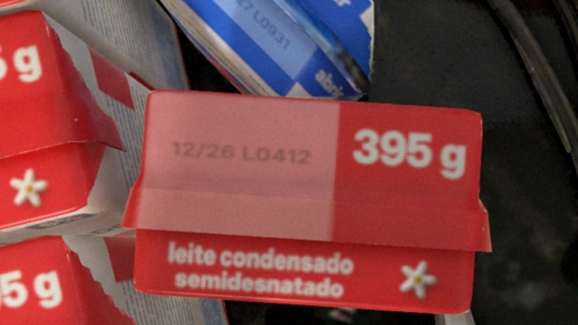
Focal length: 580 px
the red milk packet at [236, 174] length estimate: 6.8 cm.
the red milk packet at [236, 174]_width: 4.0 cm.
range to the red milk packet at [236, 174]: 11.2 cm.
